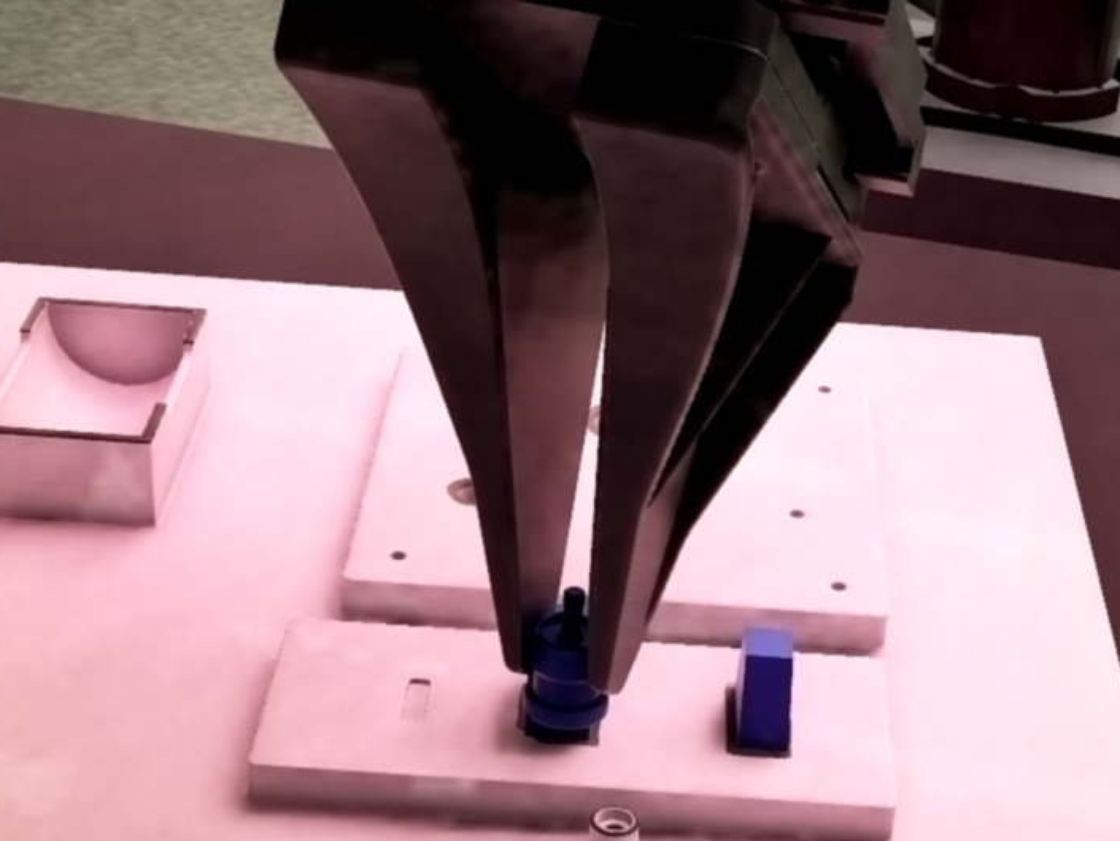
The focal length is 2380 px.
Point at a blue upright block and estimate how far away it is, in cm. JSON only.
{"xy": [774, 647], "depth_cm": 43.6}
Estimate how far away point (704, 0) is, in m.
0.28
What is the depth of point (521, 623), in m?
0.37
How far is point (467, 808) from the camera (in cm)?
43.0
